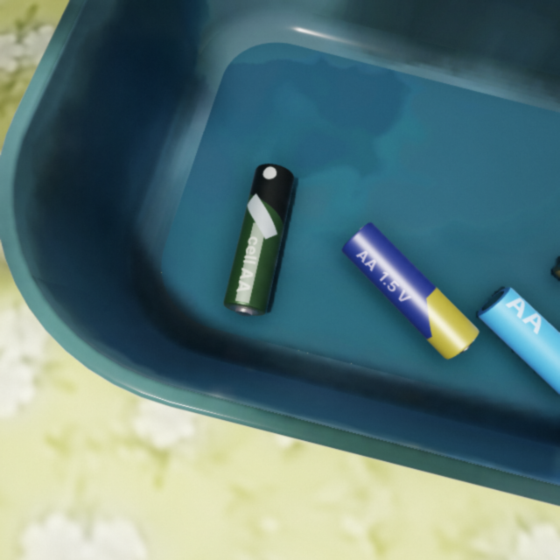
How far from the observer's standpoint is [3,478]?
13.5cm

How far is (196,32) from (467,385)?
0.15m

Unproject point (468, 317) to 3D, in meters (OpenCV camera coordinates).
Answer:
(0.064, 0.013, 0.156)

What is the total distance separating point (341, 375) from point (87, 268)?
0.269ft

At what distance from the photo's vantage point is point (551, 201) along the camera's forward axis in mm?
171

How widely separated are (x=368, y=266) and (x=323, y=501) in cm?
7.4

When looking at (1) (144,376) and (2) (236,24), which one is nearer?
(1) (144,376)

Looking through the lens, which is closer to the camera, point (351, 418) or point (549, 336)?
point (351, 418)

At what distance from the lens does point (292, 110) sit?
0.17 meters

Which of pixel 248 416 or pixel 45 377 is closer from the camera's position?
pixel 248 416

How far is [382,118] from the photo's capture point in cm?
17.6

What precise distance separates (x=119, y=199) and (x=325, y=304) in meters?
0.07

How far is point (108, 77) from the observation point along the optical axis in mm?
125

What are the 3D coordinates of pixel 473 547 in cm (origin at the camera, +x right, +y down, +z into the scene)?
(5.8, 8.1, 13.9)

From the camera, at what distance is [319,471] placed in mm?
142

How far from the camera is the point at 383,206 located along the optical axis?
0.17 m

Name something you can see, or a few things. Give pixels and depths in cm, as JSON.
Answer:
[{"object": "sky blue battery", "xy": [523, 323], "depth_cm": 14.3}, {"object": "green battery", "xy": [256, 269], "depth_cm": 14.1}]

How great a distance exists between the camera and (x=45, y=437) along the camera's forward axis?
0.14 m
